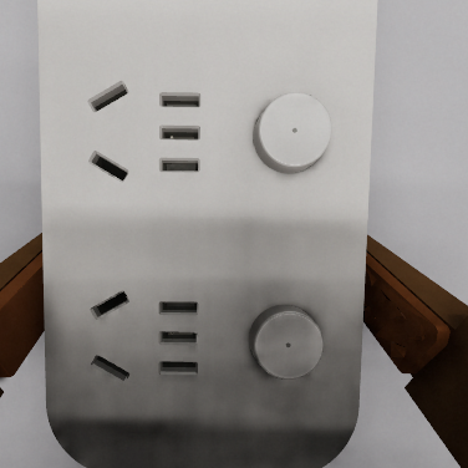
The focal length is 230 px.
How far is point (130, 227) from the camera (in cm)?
4.8
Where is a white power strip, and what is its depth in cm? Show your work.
Location: (162, 234)
Edge pixels: (42, 214), (368, 214)
Apparent size = 368 - 42 = 326 px
Actual size: about 6.6 cm
Depth = focal length * actual size / apparent size = 230 * 6.6 / 326 = 4.7 cm
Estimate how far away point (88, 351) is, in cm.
4.9
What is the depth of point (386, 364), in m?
0.089
